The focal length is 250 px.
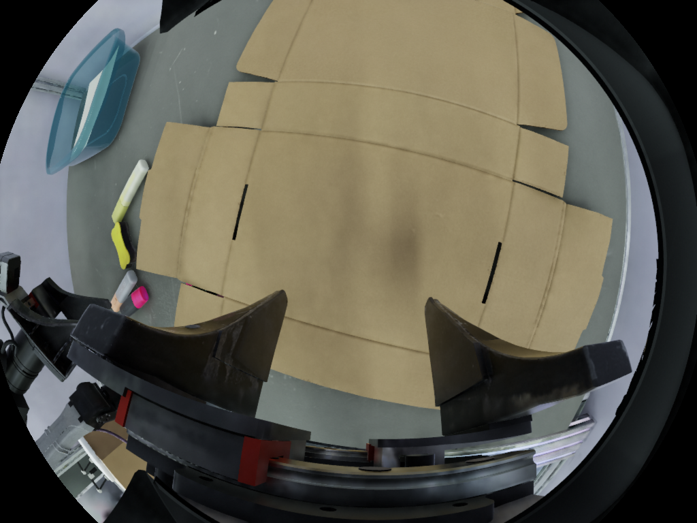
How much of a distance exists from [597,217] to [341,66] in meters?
0.300

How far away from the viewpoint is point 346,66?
199 millimetres

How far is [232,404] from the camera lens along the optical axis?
88 millimetres

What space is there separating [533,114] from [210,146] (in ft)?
1.120

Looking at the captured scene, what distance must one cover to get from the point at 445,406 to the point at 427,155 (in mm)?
199

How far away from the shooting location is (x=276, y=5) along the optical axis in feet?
0.627

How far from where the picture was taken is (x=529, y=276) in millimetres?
194

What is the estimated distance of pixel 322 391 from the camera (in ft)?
0.868

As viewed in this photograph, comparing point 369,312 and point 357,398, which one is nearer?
point 369,312

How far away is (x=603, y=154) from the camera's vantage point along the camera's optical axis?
163 millimetres

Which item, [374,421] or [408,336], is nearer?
[408,336]

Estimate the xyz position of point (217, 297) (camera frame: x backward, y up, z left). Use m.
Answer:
(-0.240, -0.039, 0.140)

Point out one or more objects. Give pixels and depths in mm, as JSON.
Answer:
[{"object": "yellow highlighter pen", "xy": [137, 179], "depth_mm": 253}, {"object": "teal plastic basin", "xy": [95, 135], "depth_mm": 217}, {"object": "yellow bone-shaped eraser", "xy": [123, 250], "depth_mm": 271}]

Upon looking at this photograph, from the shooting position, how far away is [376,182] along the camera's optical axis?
0.709ft

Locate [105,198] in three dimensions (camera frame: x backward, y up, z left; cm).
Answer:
(-29.2, 11.6, 44.8)

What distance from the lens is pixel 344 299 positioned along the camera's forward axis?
229 mm

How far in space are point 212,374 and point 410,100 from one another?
9.86 inches
